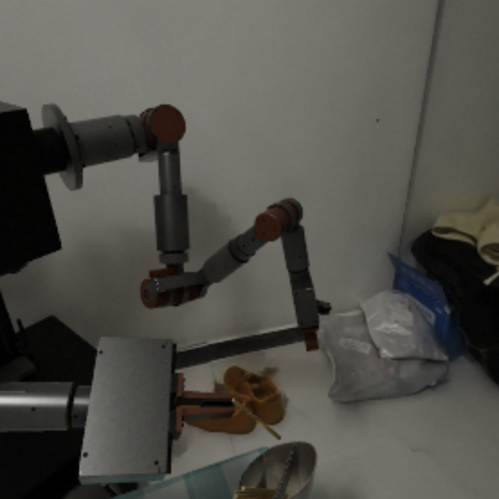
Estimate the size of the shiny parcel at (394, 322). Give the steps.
Physical size: about 28.6 cm
Opposite edges: (378, 292), (415, 358)
Size in the image = sqrt((415 - 378)^2 + (358 - 292)^2) = 76 px
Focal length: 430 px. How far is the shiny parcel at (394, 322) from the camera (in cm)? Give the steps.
Depth = focal length * physical size / size in the image = 430 * 28.6 / 76 = 161.8 cm
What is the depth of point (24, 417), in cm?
42.7
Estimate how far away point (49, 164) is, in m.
0.836
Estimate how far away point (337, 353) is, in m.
1.509
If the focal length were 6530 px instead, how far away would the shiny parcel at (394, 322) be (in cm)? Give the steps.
Depth = focal length * physical size / size in the image = 6530 * 28.6 / 76 = 2457.3 cm
